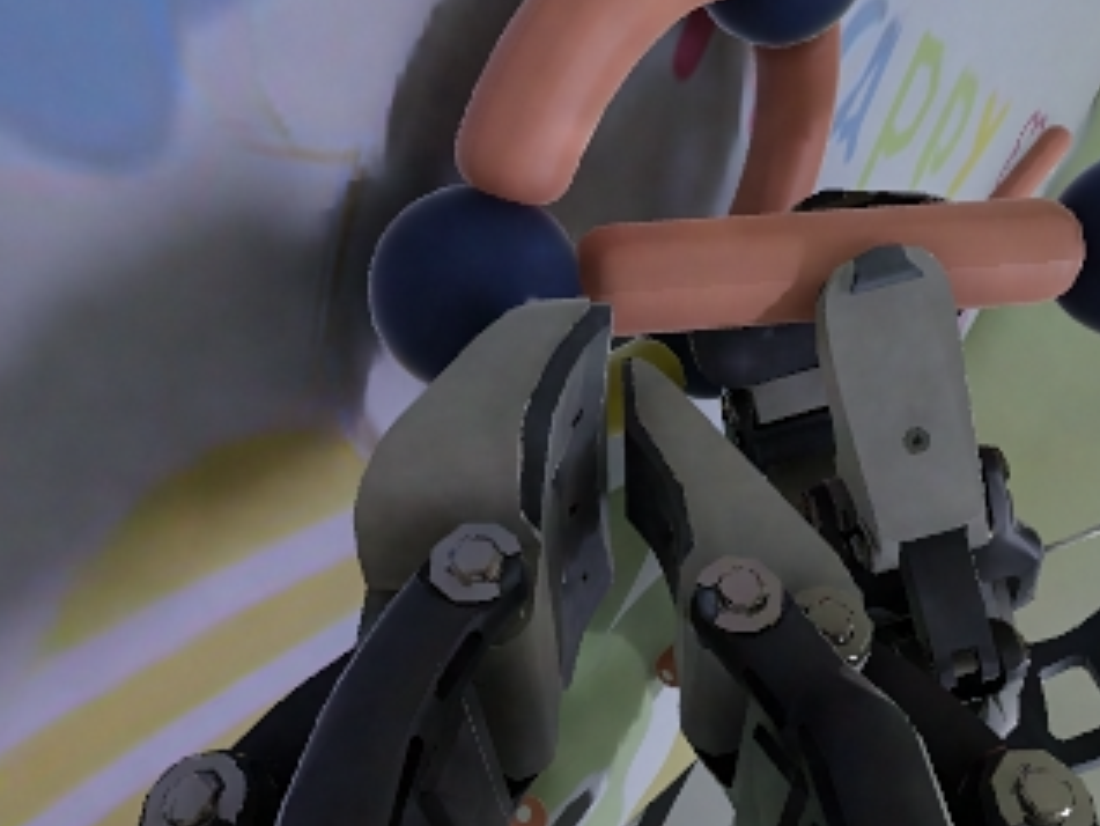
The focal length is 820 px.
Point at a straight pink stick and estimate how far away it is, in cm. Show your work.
Position in the image: (730, 262)
Opposite edges: (579, 282), (1082, 249)
Size in the image = sqrt((1082 - 579)**2 + (282 - 249)**2) = 504 px
Physical size ~ 8.4 cm
Distance from the camera = focal length * physical size / size in the image = 820 * 8.4 / 504 = 13.7 cm
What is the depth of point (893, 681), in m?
0.090
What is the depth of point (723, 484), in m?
0.102
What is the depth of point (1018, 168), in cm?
48.4
